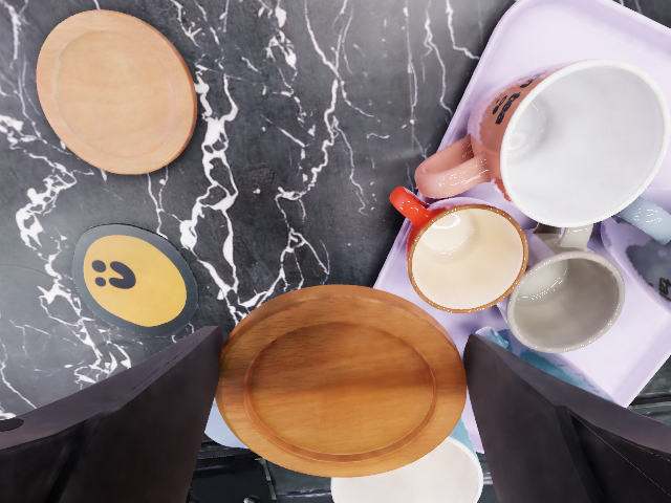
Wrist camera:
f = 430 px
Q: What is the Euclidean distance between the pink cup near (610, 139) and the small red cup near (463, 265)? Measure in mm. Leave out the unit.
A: 106
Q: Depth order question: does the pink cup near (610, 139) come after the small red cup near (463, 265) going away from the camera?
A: No.
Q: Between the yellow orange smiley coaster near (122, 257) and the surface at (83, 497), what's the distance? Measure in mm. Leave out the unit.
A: 246
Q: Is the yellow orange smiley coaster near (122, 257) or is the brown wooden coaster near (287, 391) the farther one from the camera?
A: yellow orange smiley coaster
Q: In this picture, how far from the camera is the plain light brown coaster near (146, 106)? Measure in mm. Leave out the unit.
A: 250
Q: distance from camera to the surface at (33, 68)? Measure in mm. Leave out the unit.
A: 249
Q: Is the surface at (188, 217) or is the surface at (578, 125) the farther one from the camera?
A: surface at (188, 217)
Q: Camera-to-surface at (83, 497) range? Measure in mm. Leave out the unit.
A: 73
